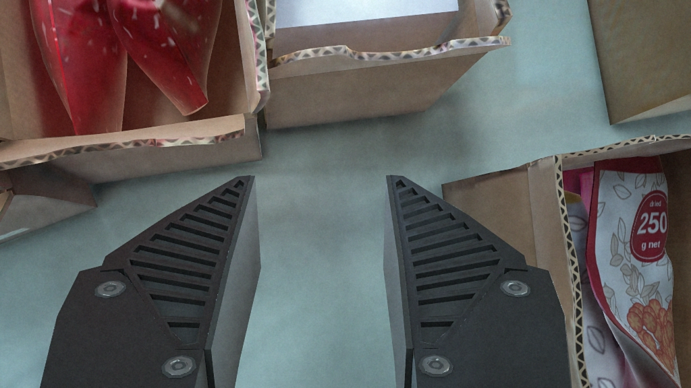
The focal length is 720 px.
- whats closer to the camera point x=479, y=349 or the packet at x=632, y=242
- Point x=479, y=349 sits closer.
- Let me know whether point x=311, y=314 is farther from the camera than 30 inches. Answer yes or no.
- No
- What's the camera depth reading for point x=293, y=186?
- Close to 18.5 inches.
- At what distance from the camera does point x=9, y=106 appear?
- Its depth is about 12.4 inches.
